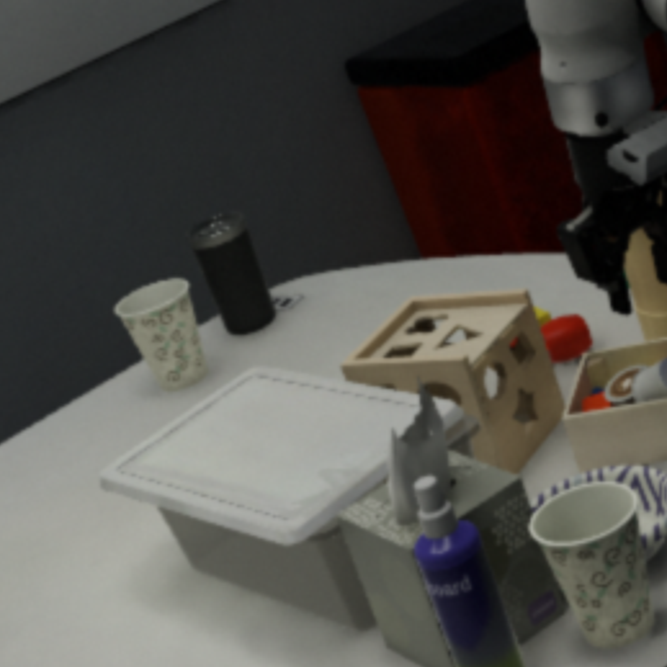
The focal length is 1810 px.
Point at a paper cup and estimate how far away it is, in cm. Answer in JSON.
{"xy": [616, 580], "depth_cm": 137.8}
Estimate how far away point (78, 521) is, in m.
1.903
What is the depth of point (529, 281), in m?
2.150
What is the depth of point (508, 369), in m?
1.713
